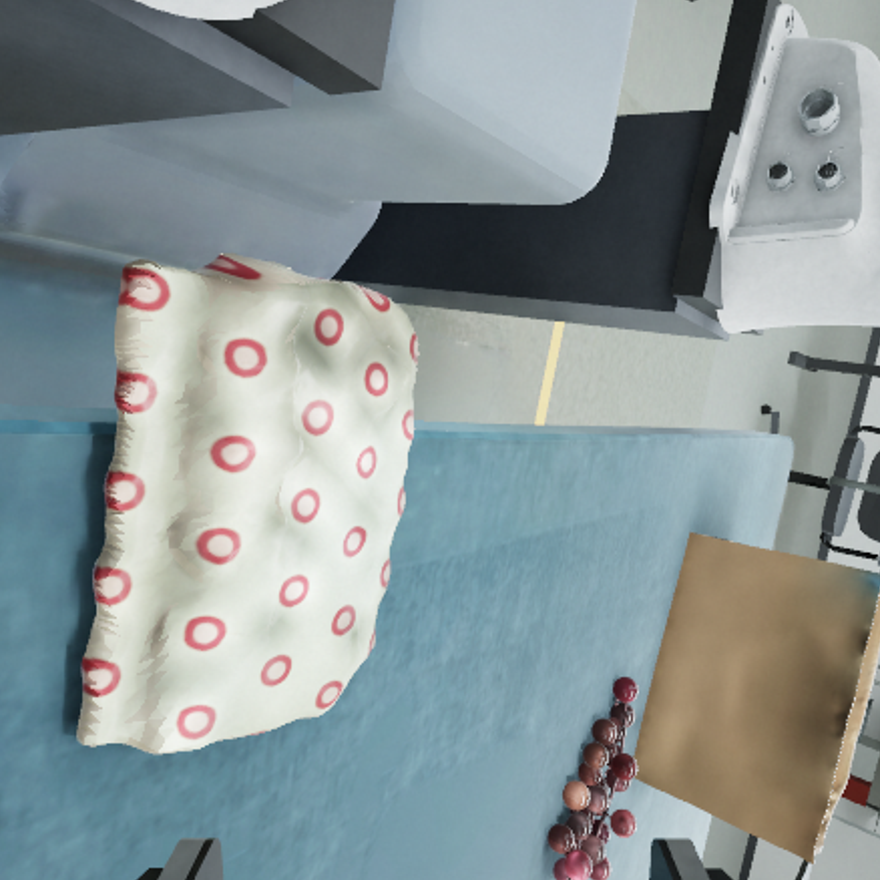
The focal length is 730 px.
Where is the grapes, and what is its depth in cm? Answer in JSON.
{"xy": [583, 860], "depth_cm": 52.9}
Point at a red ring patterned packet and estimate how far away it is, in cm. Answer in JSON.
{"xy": [248, 445], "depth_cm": 20.7}
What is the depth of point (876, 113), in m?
0.466
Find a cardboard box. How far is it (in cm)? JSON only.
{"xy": [740, 682], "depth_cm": 62.6}
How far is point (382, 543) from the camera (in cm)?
25.4
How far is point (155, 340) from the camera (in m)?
0.194
